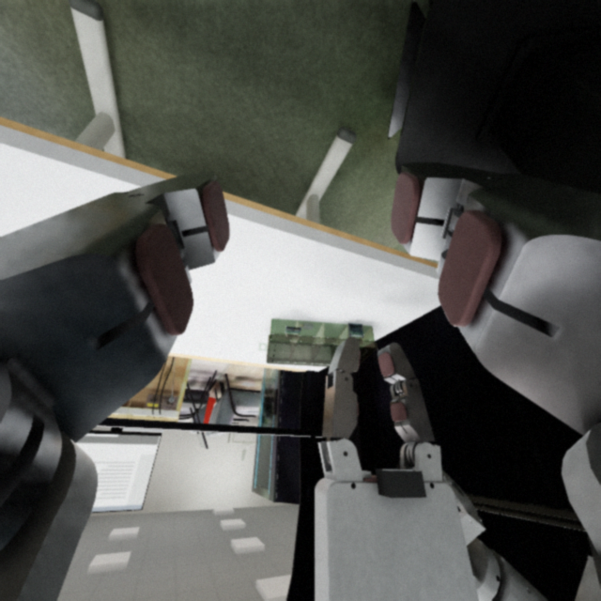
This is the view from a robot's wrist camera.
Q1. What's the length of the vector from pixel x=417, y=518 to the grey green compartment box near x=318, y=343? Use cm.
A1. 25.3 cm

Q2. What's the length of the vector from pixel x=423, y=366 to pixel x=541, y=124? Use cm.
A2. 122.5 cm

Q3. What's the length of the vector from pixel x=355, y=51 to pixel x=368, y=191? Use cm.
A3. 43.1 cm

Q4. What's the length of the vector from pixel x=306, y=112 to pixel x=58, y=22? Use cm.
A4. 64.2 cm

Q5. How much greater is the camera distance to pixel x=355, y=51 than to the grey green compartment box near x=318, y=343? Use cm.
A5. 21.9 cm

Q6. does pixel x=417, y=518 sit further than 16 cm away from the lens
A6. yes

